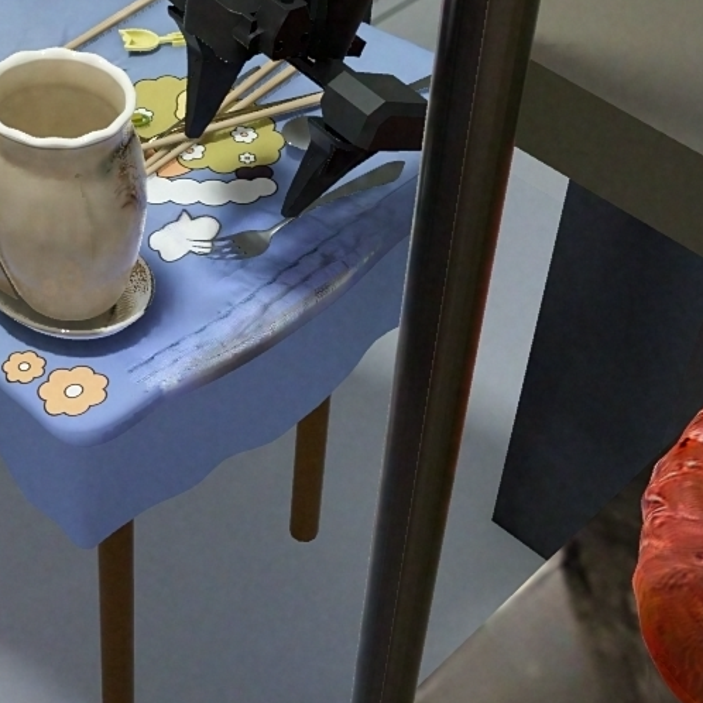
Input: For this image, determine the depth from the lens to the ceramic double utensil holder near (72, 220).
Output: I'd say 0.936 m.
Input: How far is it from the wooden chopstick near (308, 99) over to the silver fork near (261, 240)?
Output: approx 0.144 m
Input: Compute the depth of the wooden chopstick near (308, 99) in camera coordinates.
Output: 1.188 m from the camera.
